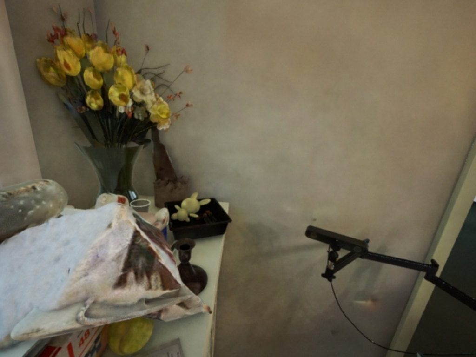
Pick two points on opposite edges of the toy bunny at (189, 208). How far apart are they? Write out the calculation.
Actual size ≈ 12.4 cm
Edges: (173, 219), (205, 199)
Size in the image = √((205 − 173)² + (219 − 199)²) = 38 px
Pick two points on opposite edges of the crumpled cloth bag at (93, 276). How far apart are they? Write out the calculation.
Actual size ≈ 13.7 cm
Edges: (82, 210), (101, 324)
Size in the image = √((101 − 82)² + (324 − 210)²) = 116 px
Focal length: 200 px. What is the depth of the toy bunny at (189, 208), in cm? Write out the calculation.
Depth = focal length × actual size / size in the image = 200 × 12.4 / 38 = 65.3 cm
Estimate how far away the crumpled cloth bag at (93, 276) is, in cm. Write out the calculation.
Depth = focal length × actual size / size in the image = 200 × 13.7 / 116 = 23.6 cm
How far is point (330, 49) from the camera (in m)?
0.652
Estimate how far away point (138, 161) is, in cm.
78.0
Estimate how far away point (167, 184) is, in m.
0.728
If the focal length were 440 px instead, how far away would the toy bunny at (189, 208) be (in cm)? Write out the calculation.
Depth = focal length × actual size / size in the image = 440 × 12.4 / 38 = 143.6 cm
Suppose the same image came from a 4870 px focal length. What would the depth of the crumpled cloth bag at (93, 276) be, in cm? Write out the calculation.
Depth = focal length × actual size / size in the image = 4870 × 13.7 / 116 = 575.2 cm
